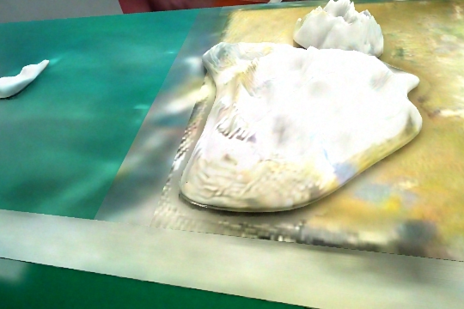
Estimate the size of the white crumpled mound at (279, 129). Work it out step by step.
True size ≈ 16.3 cm
Opposite edges: (206, 122), (408, 142)
Size in the image = √((408 - 206)² + (142 - 122)²) = 203 px
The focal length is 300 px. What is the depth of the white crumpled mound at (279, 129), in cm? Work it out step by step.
Depth = focal length · true size / size in the image = 300 · 16.3 / 203 = 24.1 cm
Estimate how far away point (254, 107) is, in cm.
28.6
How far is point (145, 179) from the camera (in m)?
0.262
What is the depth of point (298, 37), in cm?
35.4
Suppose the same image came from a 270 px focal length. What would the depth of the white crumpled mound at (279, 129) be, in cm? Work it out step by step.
Depth = focal length · true size / size in the image = 270 · 16.3 / 203 = 21.7 cm
